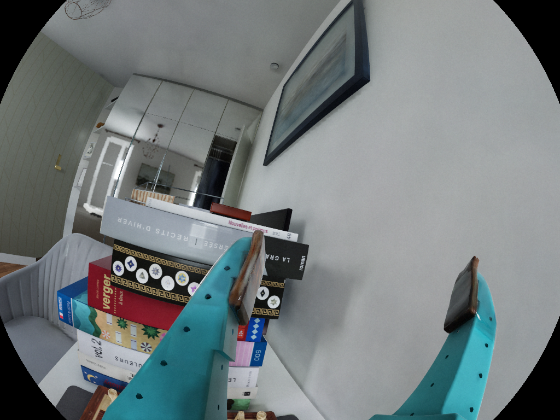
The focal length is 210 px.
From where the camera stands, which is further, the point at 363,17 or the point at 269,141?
the point at 269,141

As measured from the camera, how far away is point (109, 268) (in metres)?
0.204

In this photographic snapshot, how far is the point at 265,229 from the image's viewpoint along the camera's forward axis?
0.228 m

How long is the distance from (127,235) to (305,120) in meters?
0.688

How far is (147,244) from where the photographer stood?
0.179m

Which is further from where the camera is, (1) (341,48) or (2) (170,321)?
(1) (341,48)

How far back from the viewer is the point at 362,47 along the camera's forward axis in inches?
16.42

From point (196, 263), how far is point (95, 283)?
16.9 centimetres

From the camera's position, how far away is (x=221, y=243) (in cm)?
20.4

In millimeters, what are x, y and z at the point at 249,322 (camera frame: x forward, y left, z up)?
(261, 43, -160)

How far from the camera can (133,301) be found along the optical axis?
20.6cm

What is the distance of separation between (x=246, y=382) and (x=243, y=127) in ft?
6.019

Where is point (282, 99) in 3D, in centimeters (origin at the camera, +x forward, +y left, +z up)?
(120.1, -1.6, 71.0)

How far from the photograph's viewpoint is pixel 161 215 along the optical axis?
186mm

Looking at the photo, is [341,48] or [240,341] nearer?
[240,341]

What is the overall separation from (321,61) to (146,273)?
3.087 feet

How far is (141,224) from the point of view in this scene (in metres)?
0.178
